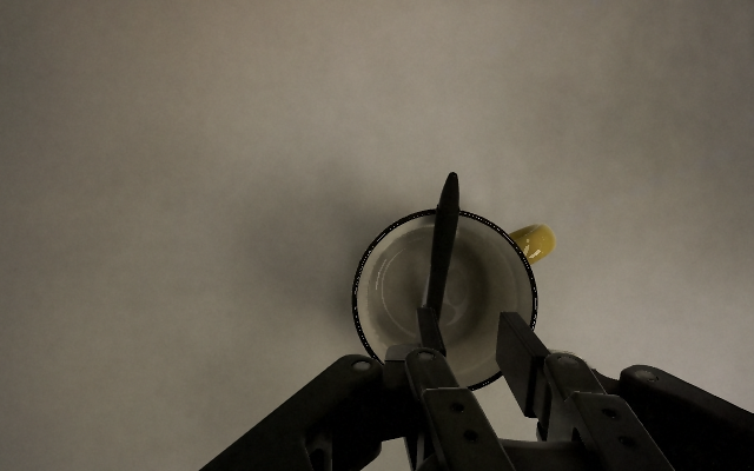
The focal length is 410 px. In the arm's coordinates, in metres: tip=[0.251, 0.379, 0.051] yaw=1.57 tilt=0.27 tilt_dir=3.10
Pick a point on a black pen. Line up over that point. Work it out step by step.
Black pen: pixel (447, 217)
Where the gripper would land: (435, 306)
Error right in the picture ≈ -0.003 m
Error up in the picture ≈ 0.050 m
Picture right, in the arm's axes = (cos(yaw), sin(yaw)) = (cos(1.57), sin(1.57)) = (0.001, 1.000)
Picture up, in the arm's axes = (-sin(yaw), cos(yaw)) = (-1.000, 0.001)
Move = error right * picture right + error up * picture up = -0.003 * (0.001, 1.000) + 0.050 * (-1.000, 0.001) = (-0.050, -0.003) m
New position = tip + move = (0.251, 0.379) + (-0.050, -0.003) = (0.201, 0.376) m
Length of the move = sqrt((-0.050)^2 + (-0.003)^2) = 0.050 m
Already lined up (within 0.02 m)? 0.050 >= 0.02, so no
